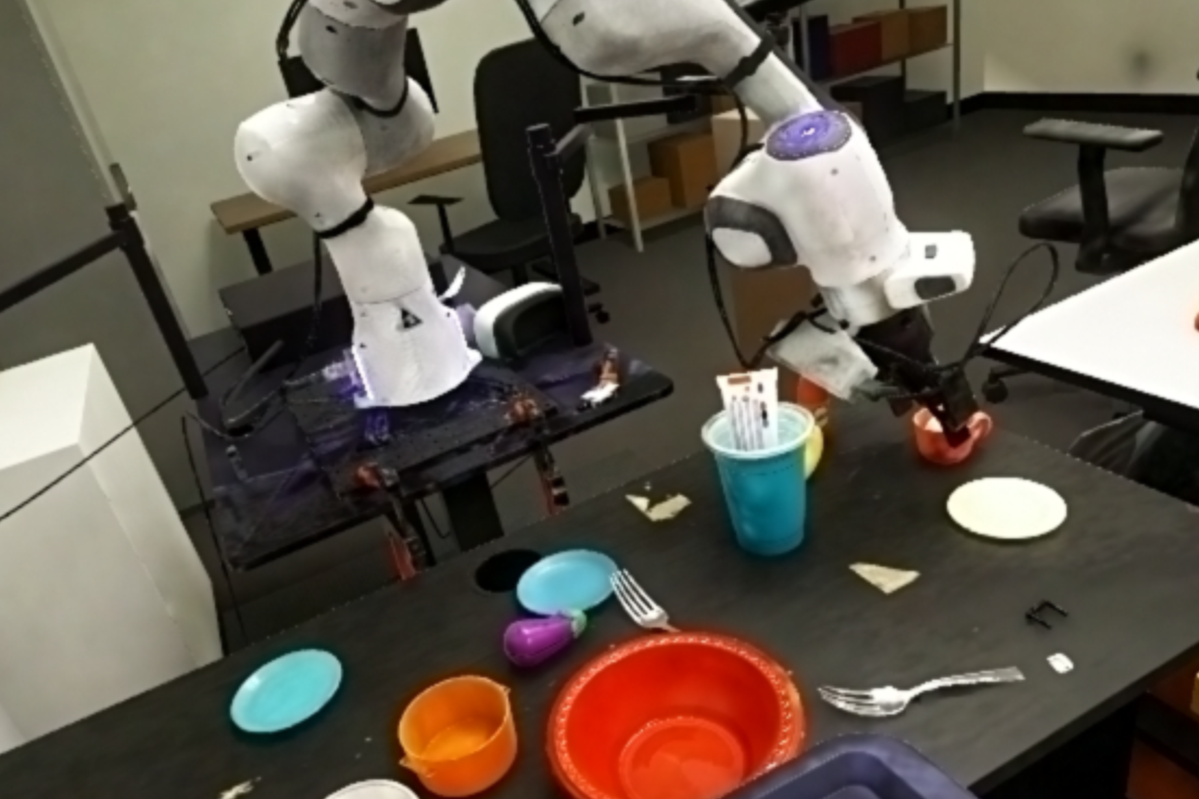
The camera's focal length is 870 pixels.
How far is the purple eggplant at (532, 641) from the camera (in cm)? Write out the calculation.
Physical size ~ 7.1 cm
Edges: (505, 649), (584, 628)
Apparent size = sqrt((584 - 505)**2 + (649 - 628)**2) = 82 px
Depth = focal length * physical size / apparent size = 870 * 7.1 / 82 = 75.3 cm
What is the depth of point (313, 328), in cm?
111.3
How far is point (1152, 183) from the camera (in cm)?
219.3
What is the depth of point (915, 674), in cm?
66.0
